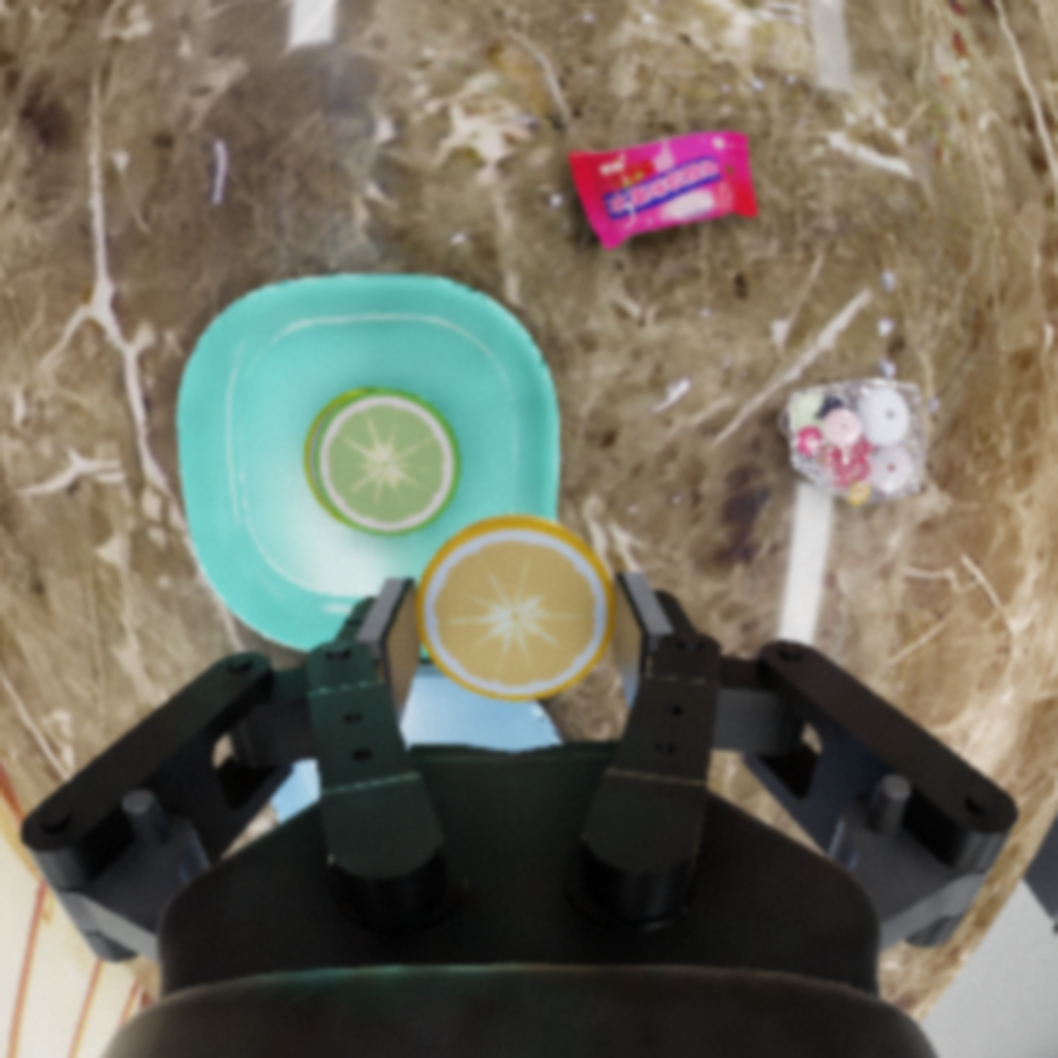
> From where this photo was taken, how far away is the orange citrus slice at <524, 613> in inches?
About 6.1 in.
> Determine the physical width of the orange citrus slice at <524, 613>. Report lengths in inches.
About 1.9 in.
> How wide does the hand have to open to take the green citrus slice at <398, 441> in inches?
About 2.0 in.
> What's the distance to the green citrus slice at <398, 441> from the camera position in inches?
About 7.9 in.
